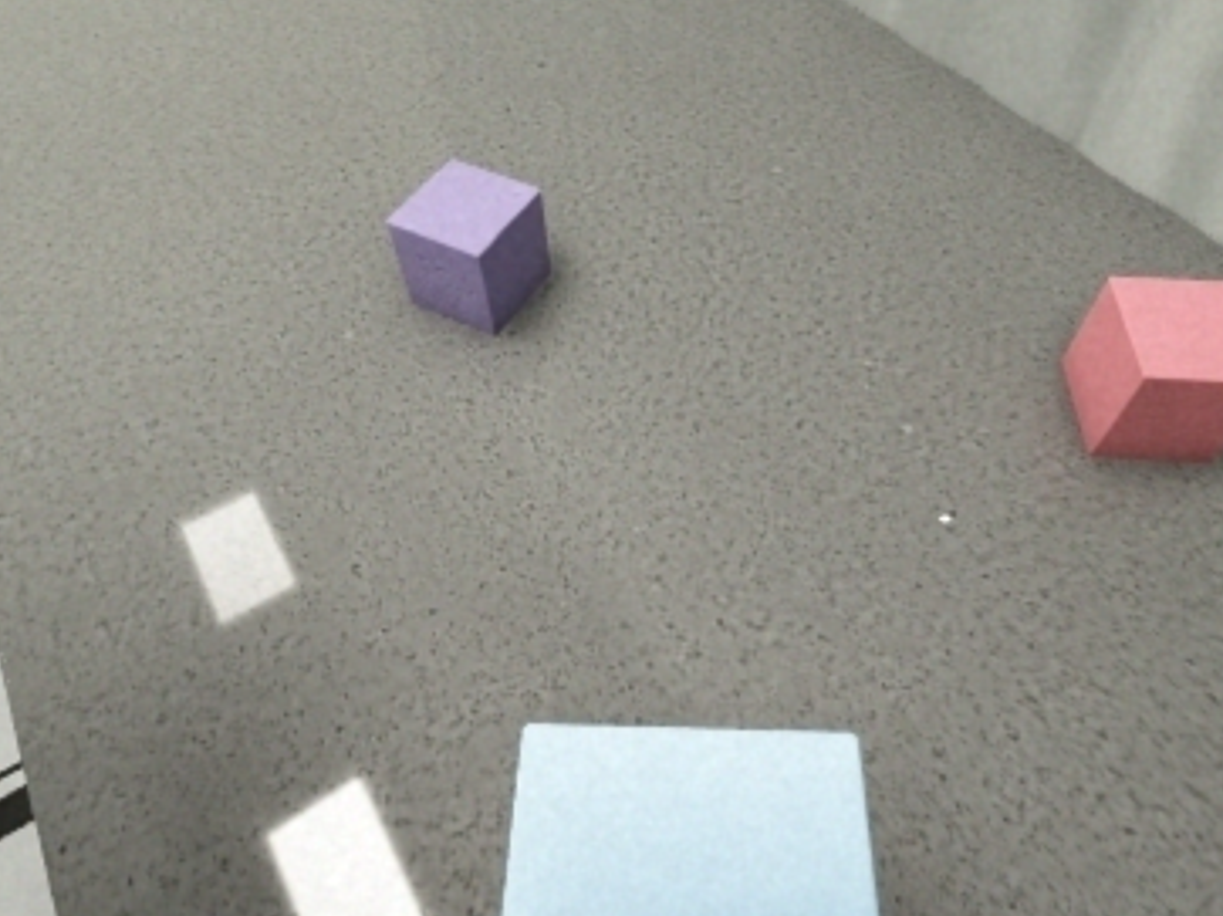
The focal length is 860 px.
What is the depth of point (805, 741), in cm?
14.0
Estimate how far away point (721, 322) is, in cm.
42.3
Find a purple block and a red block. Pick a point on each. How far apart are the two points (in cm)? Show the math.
Purple block: pixel (481, 265), depth ≈ 38.3 cm
Red block: pixel (1133, 393), depth ≈ 33.8 cm
Gap in the image plane ≈ 27.1 cm
Depth gap = 38.3 - 33.8 = 4.5 cm
Straight-line distance = sqrt(gap in the image plane^2 + depth gap^2) = sqrt(27.1^2 + 4.5^2) = 27.5 cm
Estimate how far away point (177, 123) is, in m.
0.53
